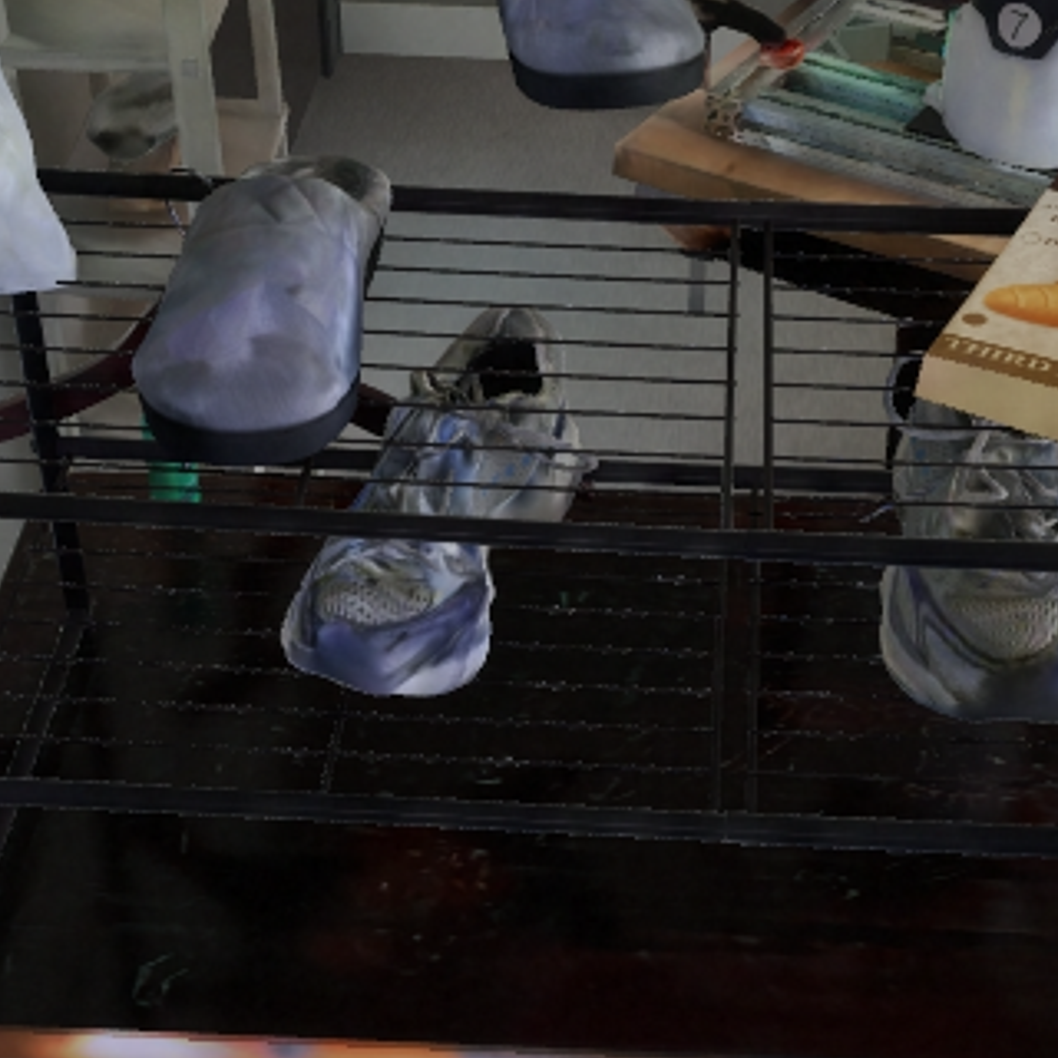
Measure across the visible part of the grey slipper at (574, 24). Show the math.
Actual size ≈ 10.0 cm
Opposite edges: (502, 24), (700, 24)
Size in the image = 700 − 502 = 198 px
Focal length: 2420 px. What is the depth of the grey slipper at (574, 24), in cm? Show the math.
Distance = focal length × actual size ÷ size in the image = 2420 × 10.0 ÷ 198 = 122.2 cm
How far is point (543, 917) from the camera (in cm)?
129.5
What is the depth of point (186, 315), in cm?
107.6
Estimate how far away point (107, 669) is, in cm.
145.2
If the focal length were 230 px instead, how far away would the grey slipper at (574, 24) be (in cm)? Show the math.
Distance = focal length × actual size ÷ size in the image = 230 × 10.0 ÷ 198 = 11.6 cm
